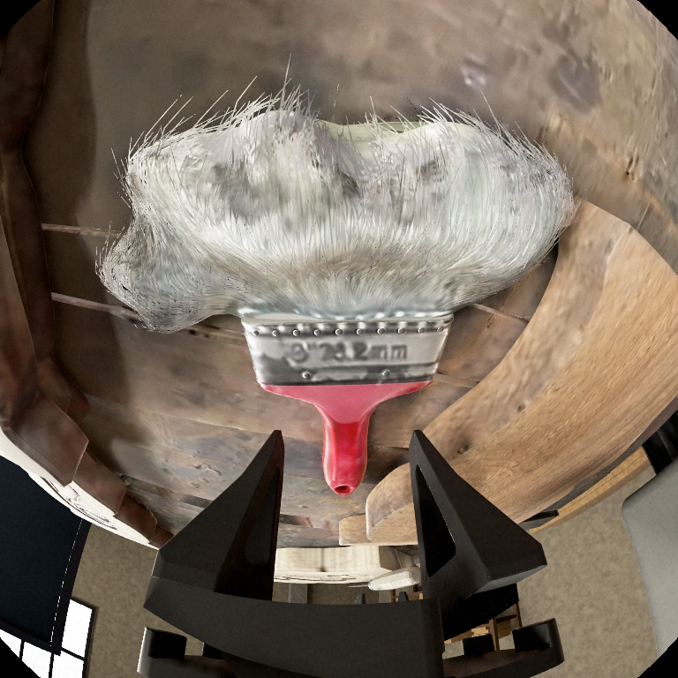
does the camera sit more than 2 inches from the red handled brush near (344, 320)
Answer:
yes
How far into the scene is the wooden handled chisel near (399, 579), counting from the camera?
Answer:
11.1 inches
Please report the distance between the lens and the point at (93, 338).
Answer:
5.0 inches
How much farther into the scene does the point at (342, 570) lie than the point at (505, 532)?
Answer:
9.8 inches
